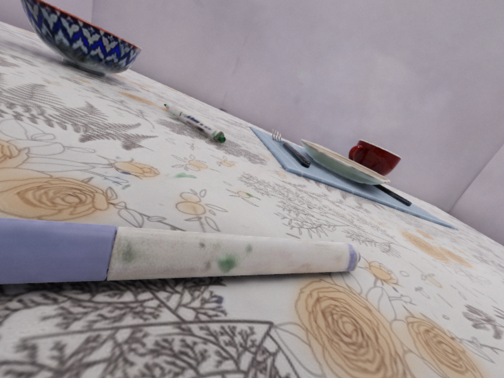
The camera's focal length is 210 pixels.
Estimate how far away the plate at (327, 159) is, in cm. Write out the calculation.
Real span ≈ 14.7 cm
Edges: (303, 147), (379, 184)
Span in pixels = sqrt((379 - 303)^2 + (184 - 147)^2) = 85 px
Distance from the camera = focal length * real span / span in pixels = 210 * 14.7 / 85 = 36.3 cm
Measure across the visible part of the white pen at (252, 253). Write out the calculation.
Real span ≈ 9.1 cm
Edges: (110, 253), (359, 253)
Span in pixels = 359 - 110 = 249 px
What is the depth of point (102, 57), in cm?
26.2
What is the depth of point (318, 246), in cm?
8.4
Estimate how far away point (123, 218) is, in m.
0.071
